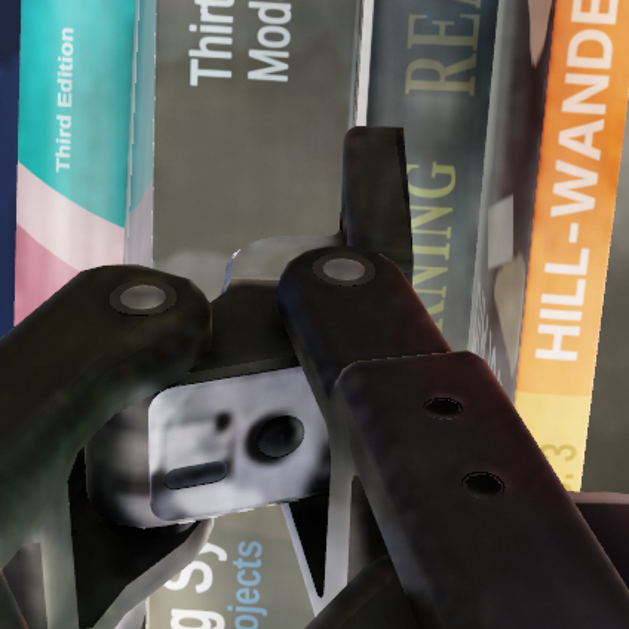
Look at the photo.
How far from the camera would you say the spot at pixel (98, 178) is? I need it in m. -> 0.235 m
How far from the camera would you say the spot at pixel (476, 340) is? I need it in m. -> 0.236 m
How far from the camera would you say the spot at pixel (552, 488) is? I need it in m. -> 0.088 m
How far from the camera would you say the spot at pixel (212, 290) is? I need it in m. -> 0.229 m
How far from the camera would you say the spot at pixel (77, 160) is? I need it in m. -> 0.233 m
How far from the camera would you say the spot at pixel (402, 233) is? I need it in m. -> 0.136 m
